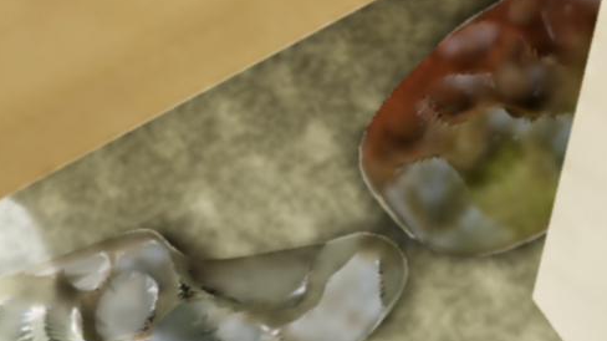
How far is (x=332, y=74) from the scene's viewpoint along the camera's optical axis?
0.55m

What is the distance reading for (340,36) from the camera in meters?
0.55

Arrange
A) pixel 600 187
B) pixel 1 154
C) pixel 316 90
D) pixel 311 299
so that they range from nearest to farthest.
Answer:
pixel 600 187, pixel 1 154, pixel 311 299, pixel 316 90

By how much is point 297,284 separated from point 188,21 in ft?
0.50

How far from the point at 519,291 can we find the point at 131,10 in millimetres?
206

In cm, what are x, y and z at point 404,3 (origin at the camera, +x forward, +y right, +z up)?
(55.7, 4.0, 6.7)

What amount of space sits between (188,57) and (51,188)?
0.15 metres

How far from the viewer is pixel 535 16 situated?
0.54m

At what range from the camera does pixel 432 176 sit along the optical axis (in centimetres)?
51.4

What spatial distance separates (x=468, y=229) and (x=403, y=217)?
24mm

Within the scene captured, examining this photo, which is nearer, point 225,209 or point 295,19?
point 295,19

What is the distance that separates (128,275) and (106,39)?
16.3 centimetres

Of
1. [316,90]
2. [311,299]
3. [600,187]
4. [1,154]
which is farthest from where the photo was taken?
[316,90]

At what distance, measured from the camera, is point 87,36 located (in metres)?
0.37

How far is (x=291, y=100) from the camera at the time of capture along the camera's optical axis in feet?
1.79

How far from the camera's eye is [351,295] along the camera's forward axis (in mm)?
504

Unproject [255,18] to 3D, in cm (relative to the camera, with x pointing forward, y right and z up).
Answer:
(41.0, -1.4, 4.5)

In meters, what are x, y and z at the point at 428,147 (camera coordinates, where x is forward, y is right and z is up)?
(0.521, 0.046, 0.009)

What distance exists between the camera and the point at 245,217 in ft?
1.74

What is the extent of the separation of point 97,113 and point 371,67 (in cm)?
16.5

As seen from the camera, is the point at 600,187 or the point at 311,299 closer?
the point at 600,187

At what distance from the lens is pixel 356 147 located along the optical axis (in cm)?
53.7
